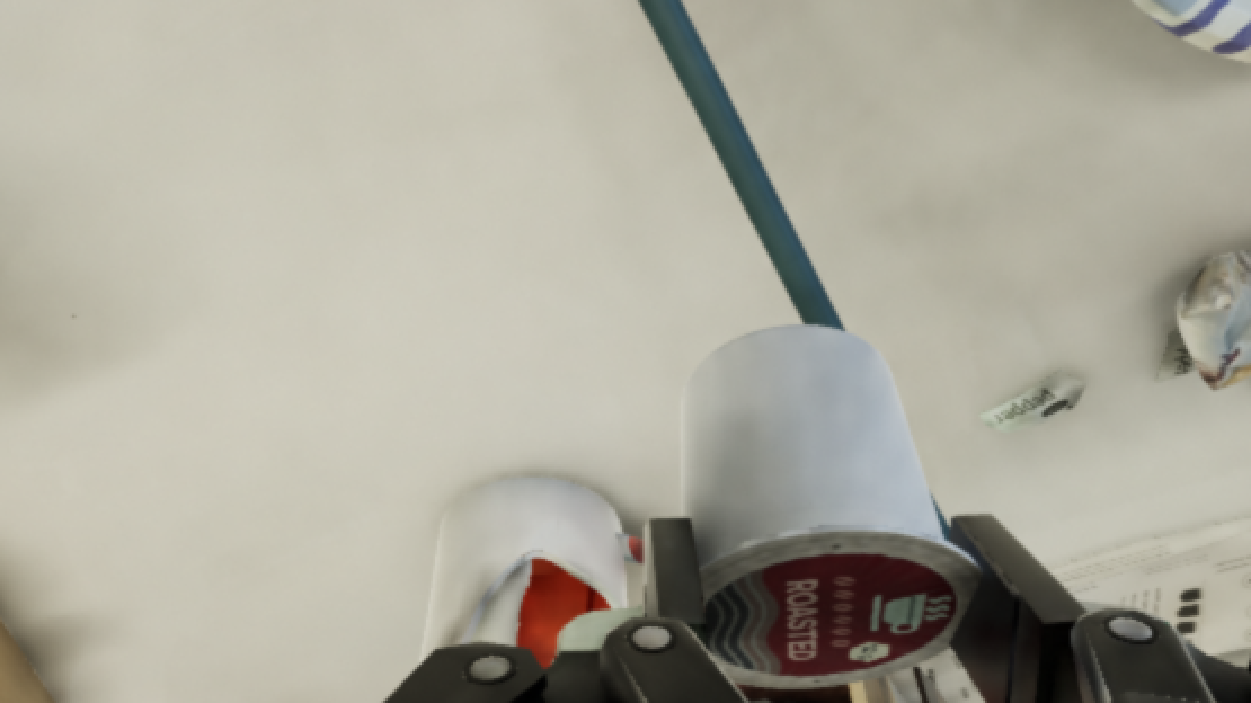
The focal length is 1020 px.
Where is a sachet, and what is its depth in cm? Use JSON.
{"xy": [1053, 399], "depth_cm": 39.2}
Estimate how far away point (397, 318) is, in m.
0.35
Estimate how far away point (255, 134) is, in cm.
30.0
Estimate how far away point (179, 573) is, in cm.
46.3
